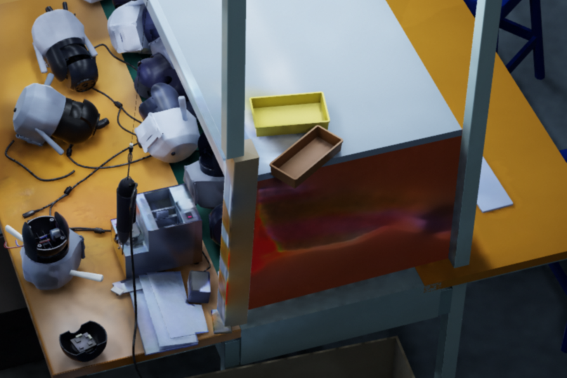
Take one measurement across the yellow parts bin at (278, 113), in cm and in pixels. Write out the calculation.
Actual span ~ 16.1 cm
Opposite edges: (252, 117), (327, 110)
Span in pixels = sqrt((327 - 252)**2 + (117 - 110)**2) = 75 px
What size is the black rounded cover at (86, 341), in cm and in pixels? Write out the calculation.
Actual span ~ 10.4 cm
Opposite edges: (64, 352), (106, 333)
Span in pixels = sqrt((106 - 64)**2 + (352 - 333)**2) = 46 px
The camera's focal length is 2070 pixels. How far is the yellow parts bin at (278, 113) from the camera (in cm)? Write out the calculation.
Distance from the camera = focal length * actual span / span in pixels = 2070 * 16.1 / 75 = 444.4 cm
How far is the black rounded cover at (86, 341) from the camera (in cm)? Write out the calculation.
Distance from the camera = focal length * actual span / span in pixels = 2070 * 10.4 / 46 = 468.0 cm
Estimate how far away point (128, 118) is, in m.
5.06
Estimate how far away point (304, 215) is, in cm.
446.5
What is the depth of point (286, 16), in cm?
465.6
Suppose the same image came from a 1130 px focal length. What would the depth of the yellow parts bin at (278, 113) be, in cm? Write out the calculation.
Distance from the camera = focal length * actual span / span in pixels = 1130 * 16.1 / 75 = 242.6 cm
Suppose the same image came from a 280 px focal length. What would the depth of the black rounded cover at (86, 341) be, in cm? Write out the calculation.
Distance from the camera = focal length * actual span / span in pixels = 280 * 10.4 / 46 = 63.3 cm
